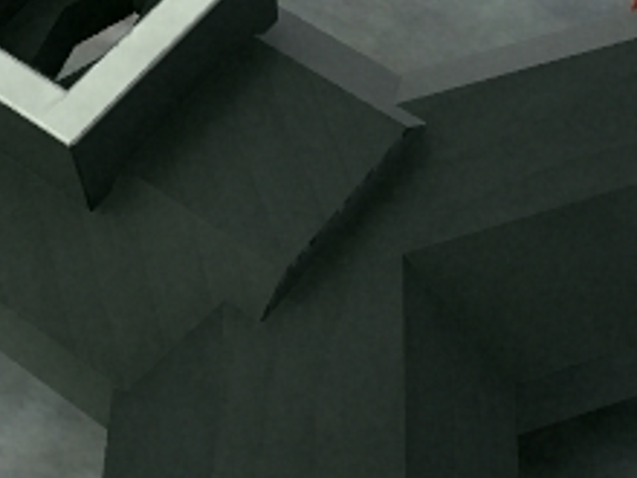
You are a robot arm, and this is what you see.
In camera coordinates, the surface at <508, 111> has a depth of 13 cm.
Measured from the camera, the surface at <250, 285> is 11 cm away.
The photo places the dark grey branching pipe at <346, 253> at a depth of 12 cm.
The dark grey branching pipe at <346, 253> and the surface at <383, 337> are 1 cm apart.
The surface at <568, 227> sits 12 cm from the camera.
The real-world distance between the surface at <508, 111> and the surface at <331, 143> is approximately 2 cm.
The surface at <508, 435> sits 12 cm from the camera.
